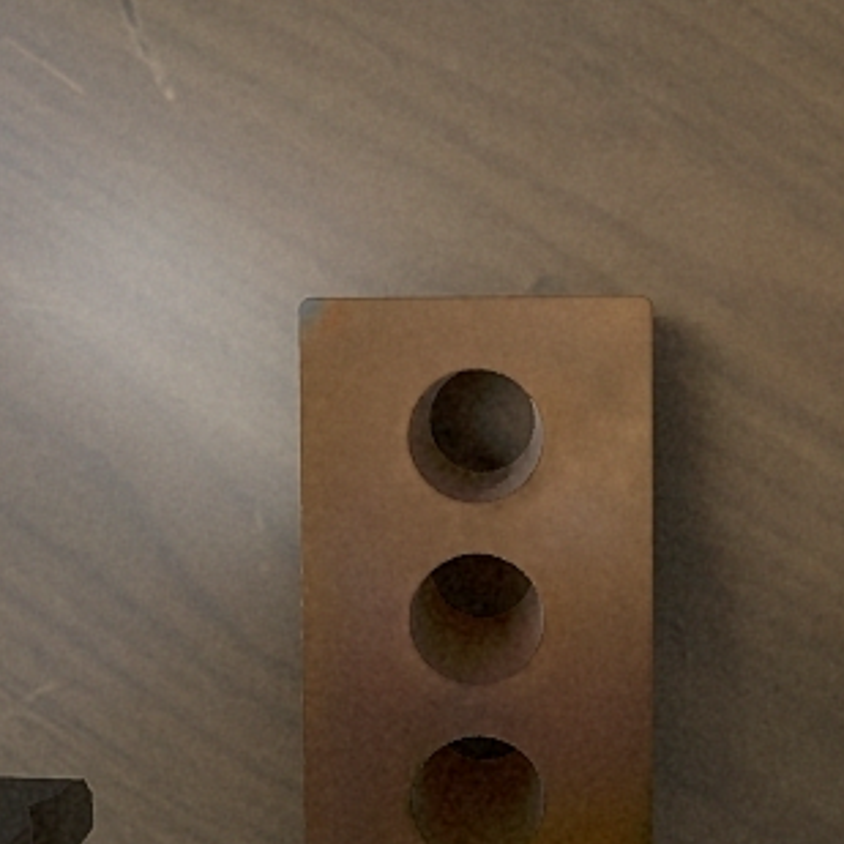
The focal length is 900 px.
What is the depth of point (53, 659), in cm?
17.8
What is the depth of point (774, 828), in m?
0.178
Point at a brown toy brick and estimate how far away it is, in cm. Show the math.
Pixel: (430, 823)
Endpoints: (303, 615), (652, 615)
Span in the image = 652 - 303 = 349 px
True span: about 5.4 cm
Depth = focal length * true span / span in the image = 900 * 5.4 / 349 = 13.9 cm
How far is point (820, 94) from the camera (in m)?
0.174
